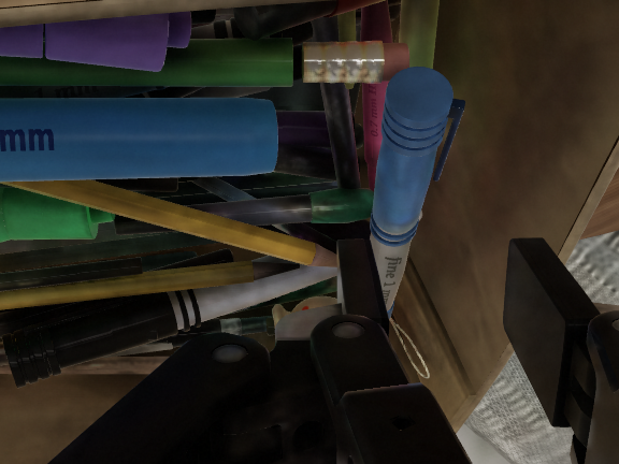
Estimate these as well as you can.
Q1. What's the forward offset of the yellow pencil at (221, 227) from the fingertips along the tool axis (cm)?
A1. That'd be 5.4 cm.

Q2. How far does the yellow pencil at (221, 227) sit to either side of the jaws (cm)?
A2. Roughly 5.1 cm to the left.

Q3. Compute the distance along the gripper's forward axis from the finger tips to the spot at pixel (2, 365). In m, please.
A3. About 0.084 m, forward only.

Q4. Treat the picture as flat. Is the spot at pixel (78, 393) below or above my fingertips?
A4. The spot at pixel (78, 393) appears below the fingertips in the picture.

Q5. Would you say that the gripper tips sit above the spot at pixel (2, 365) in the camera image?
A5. Yes.

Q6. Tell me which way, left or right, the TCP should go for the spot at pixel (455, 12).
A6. Right, no doubt.

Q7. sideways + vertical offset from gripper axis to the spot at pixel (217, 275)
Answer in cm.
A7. The gripper should go 5.5 cm to the left and 3.5 cm down.

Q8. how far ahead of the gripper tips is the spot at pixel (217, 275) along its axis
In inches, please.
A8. The spot at pixel (217, 275): 3.0 in.

